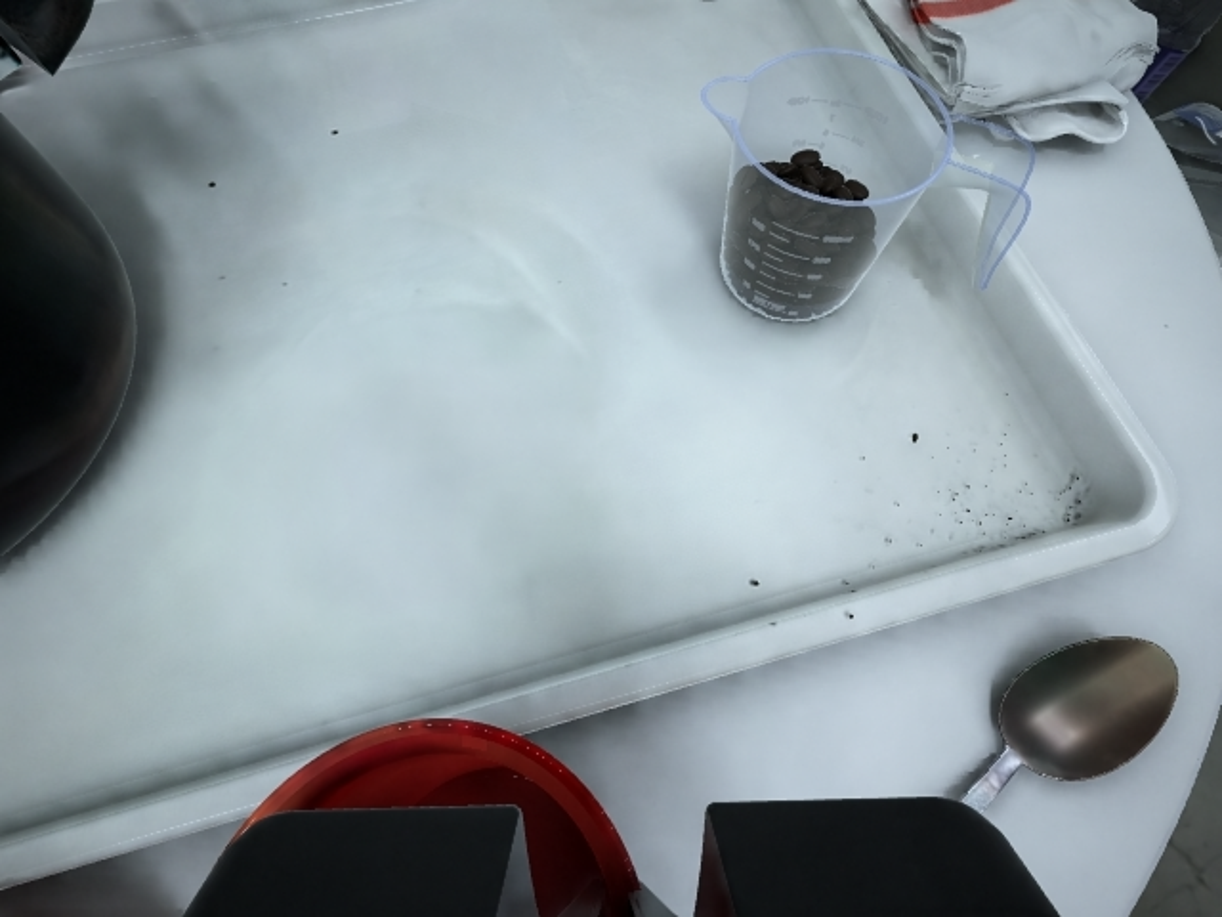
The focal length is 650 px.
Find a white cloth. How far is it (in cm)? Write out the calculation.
Position in the image: (1085, 117)
Edge pixels: (966, 112), (1124, 112)
Span in the image = 1124 − 966 = 158 px
Real span ≈ 8.7 cm
Distance from the camera = focal length × real span / span in the image = 650 × 8.7 / 158 = 35.8 cm
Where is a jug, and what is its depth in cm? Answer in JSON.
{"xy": [892, 130], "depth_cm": 27.3}
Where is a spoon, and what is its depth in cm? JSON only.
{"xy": [1074, 734], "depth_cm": 23.7}
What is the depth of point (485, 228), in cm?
33.5
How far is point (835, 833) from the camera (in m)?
0.043
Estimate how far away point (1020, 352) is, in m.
0.294
